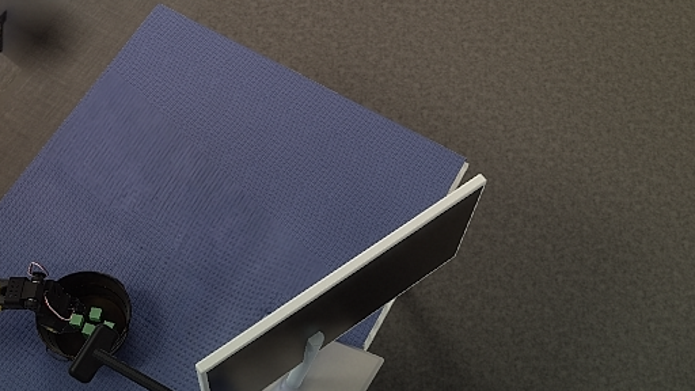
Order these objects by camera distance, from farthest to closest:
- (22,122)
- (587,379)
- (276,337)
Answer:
(22,122) → (587,379) → (276,337)

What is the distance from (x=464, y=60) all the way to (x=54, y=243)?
61.95 inches

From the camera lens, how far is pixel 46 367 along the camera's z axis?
2019 mm

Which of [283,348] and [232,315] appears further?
[232,315]

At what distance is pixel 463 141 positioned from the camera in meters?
3.132

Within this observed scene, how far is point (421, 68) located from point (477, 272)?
0.693 m

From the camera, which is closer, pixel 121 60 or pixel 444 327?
pixel 121 60

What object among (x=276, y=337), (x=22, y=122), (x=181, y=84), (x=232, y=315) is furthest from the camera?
(x=22, y=122)

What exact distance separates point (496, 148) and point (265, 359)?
5.383 ft

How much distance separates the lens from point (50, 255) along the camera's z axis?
2117 millimetres

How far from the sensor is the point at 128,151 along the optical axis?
7.313ft

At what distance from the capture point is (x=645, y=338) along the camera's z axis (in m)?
2.896

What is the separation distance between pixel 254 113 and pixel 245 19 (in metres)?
1.055

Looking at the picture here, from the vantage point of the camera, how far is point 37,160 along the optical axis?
2205 millimetres

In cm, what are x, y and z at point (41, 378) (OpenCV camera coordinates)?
(-58.0, 34.6, 201.0)

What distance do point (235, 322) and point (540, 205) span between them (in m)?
1.278

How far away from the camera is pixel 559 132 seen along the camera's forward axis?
3.169 meters

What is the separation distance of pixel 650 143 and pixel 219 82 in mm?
1498

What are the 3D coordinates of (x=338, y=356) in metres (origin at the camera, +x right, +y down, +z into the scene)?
(-0.017, 0.316, 2.047)

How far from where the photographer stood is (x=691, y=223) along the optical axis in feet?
10.049

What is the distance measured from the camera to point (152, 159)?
7.297 ft

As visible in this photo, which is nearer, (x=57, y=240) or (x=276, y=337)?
(x=276, y=337)

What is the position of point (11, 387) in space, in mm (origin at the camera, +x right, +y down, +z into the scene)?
(-632, 362, 1998)
